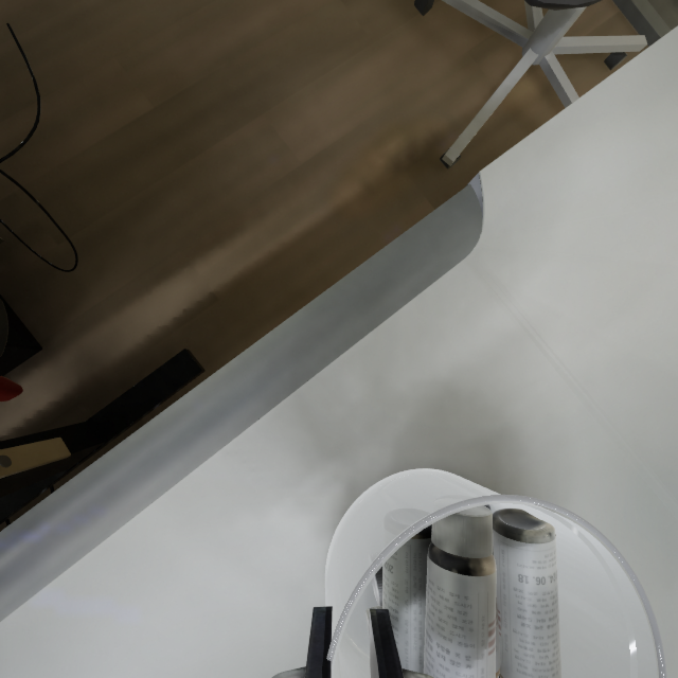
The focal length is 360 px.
The spot at (64, 186) is how far from the spot at (188, 436)? In m, please.
=> About 1.006 m.
farther from camera: the spot at (41, 18) or the white bottle at (469, 637)?
=> The spot at (41, 18).
Work out how much farther the spot at (64, 186) lies from the camera than the spot at (188, 436) does. In m, please.
=> About 0.693 m.
Would the spot at (65, 485) be farther from the viewpoint than the spot at (24, 287)?
=> No.
